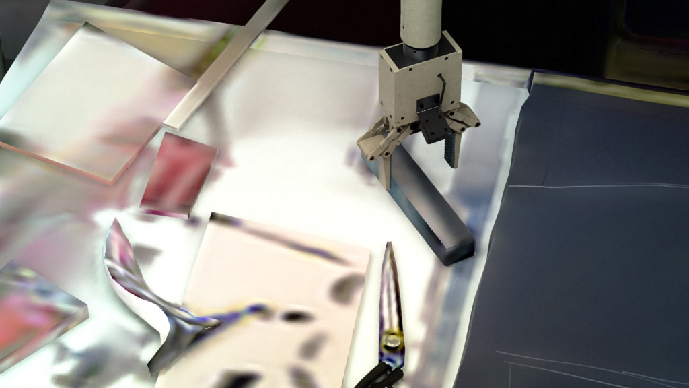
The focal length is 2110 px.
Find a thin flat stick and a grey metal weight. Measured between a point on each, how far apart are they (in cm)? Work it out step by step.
Thin flat stick: at (193, 98), depth ≈ 257.8 cm
Grey metal weight: at (412, 181), depth ≈ 244.2 cm
Gap in the image plane ≈ 28.2 cm
Depth gap = 257.8 − 244.2 = 13.6 cm
Total distance = √(gap in the image plane² + depth gap²) = √(28.2² + 13.6²) = 31.3 cm
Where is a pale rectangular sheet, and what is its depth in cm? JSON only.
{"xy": [79, 98], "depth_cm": 257.9}
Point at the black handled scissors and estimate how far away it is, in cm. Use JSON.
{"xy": [393, 364], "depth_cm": 227.0}
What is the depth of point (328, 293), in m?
2.346
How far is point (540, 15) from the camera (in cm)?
353.0
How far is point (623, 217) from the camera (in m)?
2.409
